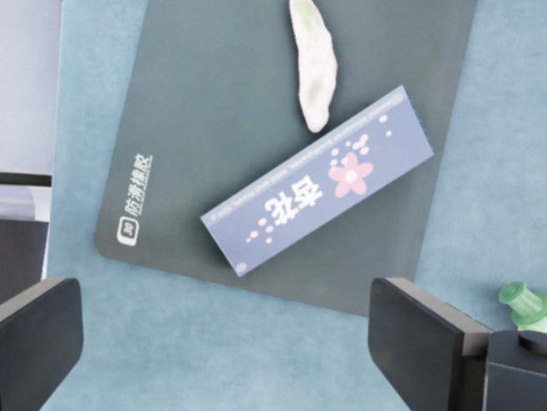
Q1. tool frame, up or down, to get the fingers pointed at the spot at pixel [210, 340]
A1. down

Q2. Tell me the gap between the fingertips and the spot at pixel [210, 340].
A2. 21.1 centimeters

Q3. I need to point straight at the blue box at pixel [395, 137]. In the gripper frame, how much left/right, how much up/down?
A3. 11.3 centimeters to the right; 5.9 centimeters up

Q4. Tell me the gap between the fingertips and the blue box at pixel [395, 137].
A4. 21.2 centimeters

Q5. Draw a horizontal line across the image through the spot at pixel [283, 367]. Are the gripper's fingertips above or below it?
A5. above

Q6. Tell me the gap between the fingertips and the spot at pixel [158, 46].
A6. 26.6 centimeters

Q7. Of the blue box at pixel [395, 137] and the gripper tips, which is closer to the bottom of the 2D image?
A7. the gripper tips

